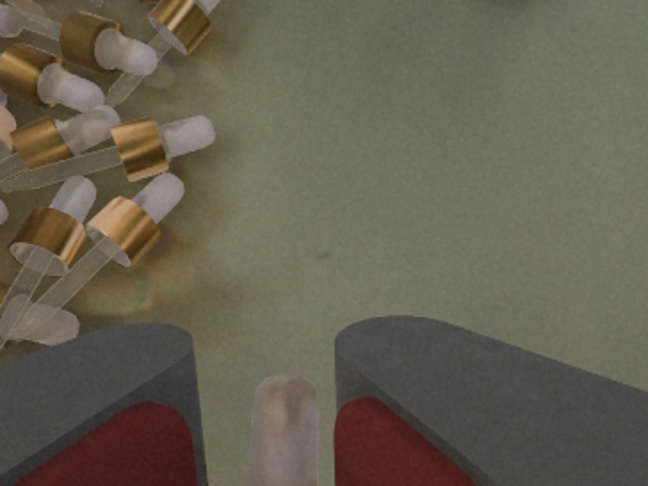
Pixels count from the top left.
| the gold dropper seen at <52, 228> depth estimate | 17 cm |
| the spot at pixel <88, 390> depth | 6 cm |
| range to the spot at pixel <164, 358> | 7 cm |
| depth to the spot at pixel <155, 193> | 19 cm |
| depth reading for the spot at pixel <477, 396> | 6 cm |
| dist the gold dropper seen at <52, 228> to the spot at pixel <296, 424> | 12 cm |
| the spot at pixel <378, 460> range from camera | 6 cm |
